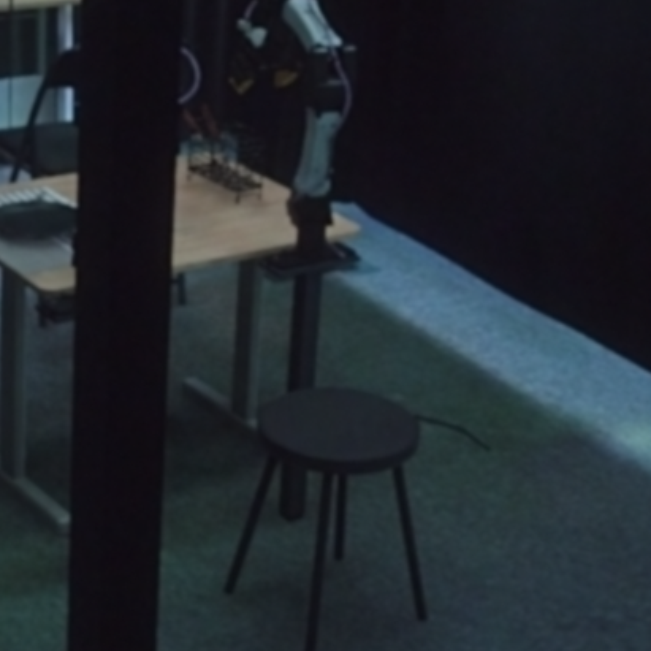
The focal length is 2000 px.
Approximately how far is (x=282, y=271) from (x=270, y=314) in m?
1.379

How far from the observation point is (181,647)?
3882 millimetres

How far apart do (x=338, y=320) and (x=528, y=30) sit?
968mm

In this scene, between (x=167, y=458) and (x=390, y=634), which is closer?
(x=390, y=634)

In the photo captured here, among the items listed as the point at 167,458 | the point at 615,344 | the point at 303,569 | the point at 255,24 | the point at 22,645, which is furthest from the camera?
the point at 255,24

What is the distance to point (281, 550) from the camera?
4.259 metres

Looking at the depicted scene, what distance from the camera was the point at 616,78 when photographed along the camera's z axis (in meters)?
4.788

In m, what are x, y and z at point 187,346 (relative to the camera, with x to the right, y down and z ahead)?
(-0.361, 0.054, 5.222)

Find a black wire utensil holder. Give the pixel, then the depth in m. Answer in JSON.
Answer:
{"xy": [216, 168], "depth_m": 4.496}

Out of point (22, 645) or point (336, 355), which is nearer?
point (22, 645)

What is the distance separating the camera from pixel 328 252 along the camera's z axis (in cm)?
417.3

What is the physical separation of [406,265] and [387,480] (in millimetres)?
1391

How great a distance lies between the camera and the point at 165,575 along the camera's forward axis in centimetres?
412.8

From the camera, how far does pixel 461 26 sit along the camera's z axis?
5249mm

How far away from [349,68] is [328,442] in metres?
0.752

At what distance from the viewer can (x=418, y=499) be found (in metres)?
4.517

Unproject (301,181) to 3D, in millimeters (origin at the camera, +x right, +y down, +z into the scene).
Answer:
(-49, -295, 4085)

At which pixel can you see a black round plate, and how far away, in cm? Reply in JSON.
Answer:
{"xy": [43, 211], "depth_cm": 430.1}

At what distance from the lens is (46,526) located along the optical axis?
4265 millimetres
